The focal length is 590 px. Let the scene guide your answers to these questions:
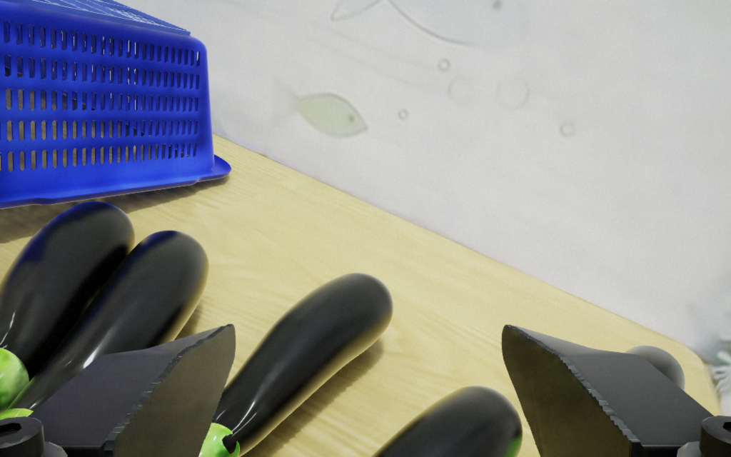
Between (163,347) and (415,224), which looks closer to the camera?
(163,347)

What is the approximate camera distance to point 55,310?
23.6 cm

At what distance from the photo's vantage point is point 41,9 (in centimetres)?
33.1

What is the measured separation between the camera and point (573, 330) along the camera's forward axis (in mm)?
434

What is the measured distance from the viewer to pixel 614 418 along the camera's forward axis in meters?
0.069

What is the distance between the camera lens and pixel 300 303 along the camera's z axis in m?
0.285

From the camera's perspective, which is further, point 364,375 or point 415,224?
point 415,224

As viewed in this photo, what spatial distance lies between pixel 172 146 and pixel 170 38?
7.7 cm

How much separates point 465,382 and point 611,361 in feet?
0.838

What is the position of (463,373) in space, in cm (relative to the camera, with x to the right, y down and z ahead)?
(5.7, 8.4, 33.9)

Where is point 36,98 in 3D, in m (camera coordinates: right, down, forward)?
(-0.186, -0.074, 0.331)

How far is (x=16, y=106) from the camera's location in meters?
0.321

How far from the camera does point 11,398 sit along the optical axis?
0.207 meters

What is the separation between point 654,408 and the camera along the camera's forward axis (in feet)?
0.235

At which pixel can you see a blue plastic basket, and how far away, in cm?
(175, 106), 43.5 cm

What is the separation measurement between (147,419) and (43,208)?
33.9cm

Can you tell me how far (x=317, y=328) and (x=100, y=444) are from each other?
0.673 ft

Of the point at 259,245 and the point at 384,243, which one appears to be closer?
the point at 259,245
